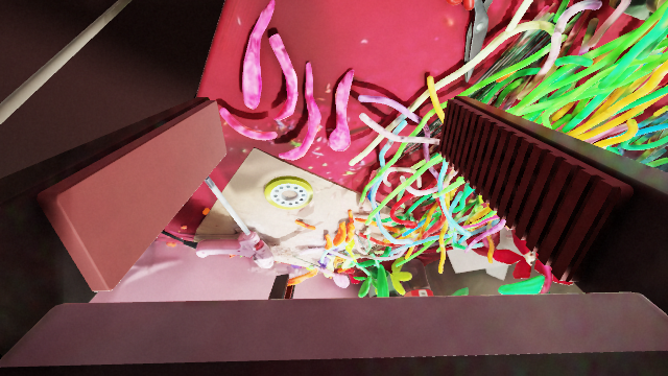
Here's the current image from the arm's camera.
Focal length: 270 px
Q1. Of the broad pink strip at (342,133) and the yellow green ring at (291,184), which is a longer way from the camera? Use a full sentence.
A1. When the broad pink strip at (342,133) and the yellow green ring at (291,184) are compared by camera distance, the farther is the yellow green ring.

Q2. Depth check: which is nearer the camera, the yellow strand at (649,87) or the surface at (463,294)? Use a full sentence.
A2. Comparing how far the yellow strand at (649,87) and the surface at (463,294) are from the camera, the nearer is the yellow strand at (649,87).

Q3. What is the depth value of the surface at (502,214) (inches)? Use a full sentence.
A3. The range from the camera to the surface at (502,214) is 2.8 in.

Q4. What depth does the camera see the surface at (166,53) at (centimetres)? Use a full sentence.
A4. In camera coordinates, the surface at (166,53) has a depth of 93.0 cm.

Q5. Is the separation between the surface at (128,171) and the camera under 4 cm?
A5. No

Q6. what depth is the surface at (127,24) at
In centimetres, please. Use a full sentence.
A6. The estimated depth of the surface at (127,24) from the camera is 85.3 cm.

